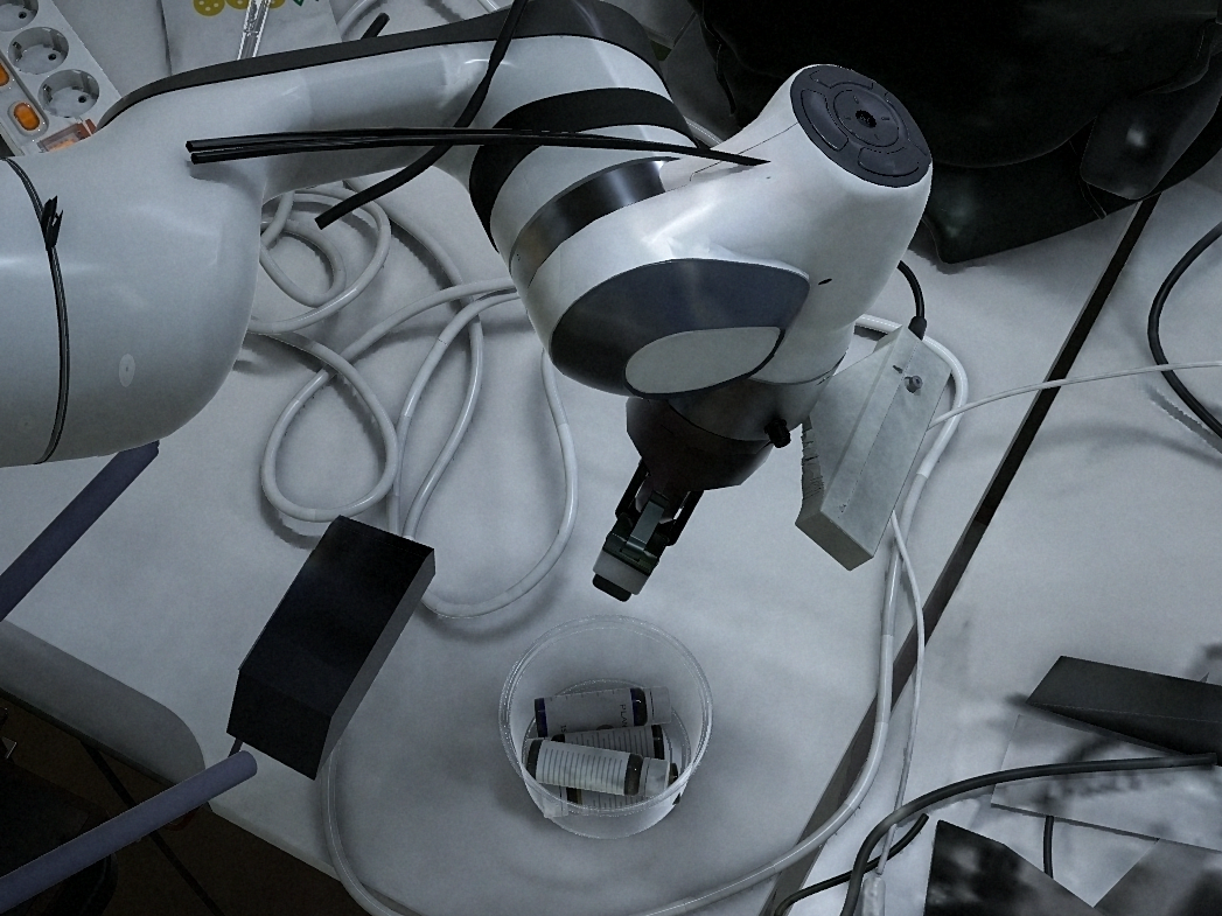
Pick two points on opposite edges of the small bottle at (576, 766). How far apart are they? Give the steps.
Actual size ≈ 6.7 cm
Edges: (527, 759), (646, 777)
Apparent size = sqrt((646 - 527)^2 + (777 - 759)^2) = 120 px
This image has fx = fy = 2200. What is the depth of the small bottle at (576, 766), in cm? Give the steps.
Distance = focal length * actual size / apparent size = 2200 * 6.7 / 120 = 122.8 cm
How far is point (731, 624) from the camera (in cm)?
132.9
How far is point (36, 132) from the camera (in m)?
1.420
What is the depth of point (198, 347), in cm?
78.1
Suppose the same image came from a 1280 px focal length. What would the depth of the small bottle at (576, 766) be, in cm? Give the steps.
Distance = focal length * actual size / apparent size = 1280 * 6.7 / 120 = 71.5 cm
